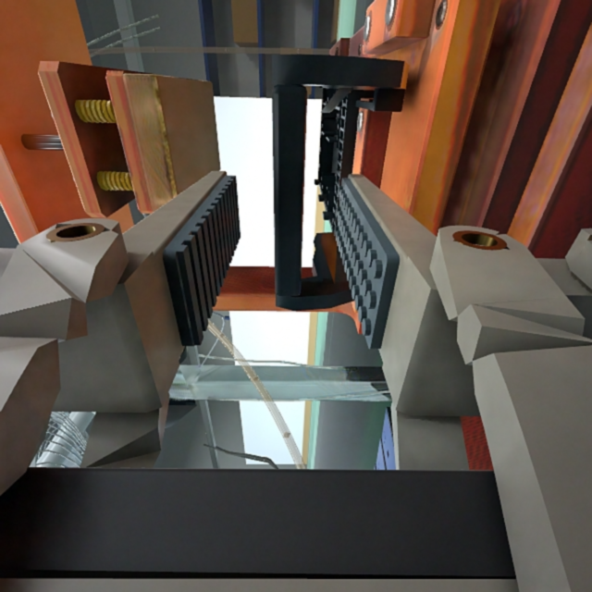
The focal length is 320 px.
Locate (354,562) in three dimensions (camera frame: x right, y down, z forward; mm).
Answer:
(3, 13, 16)

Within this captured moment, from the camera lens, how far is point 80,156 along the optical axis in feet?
0.543

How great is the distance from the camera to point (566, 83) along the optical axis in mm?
81

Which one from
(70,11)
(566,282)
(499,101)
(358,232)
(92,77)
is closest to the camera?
(566,282)

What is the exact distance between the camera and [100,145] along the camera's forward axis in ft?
0.590

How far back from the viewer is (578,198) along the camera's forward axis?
8.6 cm

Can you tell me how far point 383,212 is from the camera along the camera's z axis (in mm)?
64

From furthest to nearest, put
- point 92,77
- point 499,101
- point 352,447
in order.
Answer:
point 352,447 → point 92,77 → point 499,101

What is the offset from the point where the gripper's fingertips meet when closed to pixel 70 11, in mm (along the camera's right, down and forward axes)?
(-151, -167, 120)

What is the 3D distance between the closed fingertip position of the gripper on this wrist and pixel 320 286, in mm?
34

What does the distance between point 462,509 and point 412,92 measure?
121 millimetres

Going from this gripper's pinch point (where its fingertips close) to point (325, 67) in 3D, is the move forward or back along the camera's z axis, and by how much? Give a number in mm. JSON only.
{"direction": "back", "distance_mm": 20}

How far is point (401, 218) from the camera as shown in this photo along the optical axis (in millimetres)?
61

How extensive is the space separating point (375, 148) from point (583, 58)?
0.066m

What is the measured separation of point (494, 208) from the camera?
0.098 m

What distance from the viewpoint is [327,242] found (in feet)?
0.469

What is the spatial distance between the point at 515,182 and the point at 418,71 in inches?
1.80

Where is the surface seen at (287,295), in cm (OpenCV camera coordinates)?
(-0.3, 0.0, 11.2)

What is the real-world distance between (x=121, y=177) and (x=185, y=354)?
204 mm

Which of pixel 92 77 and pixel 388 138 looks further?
pixel 92 77

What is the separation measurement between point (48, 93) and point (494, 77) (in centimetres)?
18.7

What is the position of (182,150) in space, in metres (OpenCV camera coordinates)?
(-0.065, -0.084, 0.184)

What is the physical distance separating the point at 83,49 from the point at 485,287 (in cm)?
31.9

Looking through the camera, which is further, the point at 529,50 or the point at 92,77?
the point at 92,77

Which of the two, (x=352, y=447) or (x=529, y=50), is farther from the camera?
(x=352, y=447)

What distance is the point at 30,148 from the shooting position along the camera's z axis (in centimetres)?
18.2

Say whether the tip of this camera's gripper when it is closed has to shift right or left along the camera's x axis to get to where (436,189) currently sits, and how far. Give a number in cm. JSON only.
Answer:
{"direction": "right", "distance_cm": 4.7}
